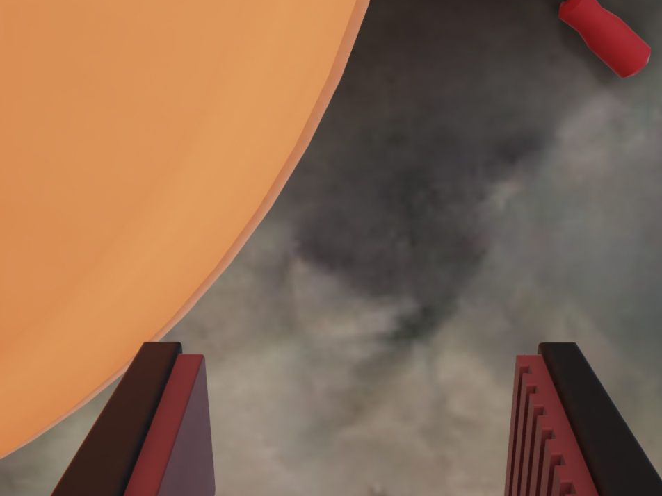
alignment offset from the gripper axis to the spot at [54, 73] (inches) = left by 2, up by 1
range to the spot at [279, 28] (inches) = 5
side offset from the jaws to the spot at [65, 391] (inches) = left by 2
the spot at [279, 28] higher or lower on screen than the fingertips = higher
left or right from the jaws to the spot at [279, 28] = left
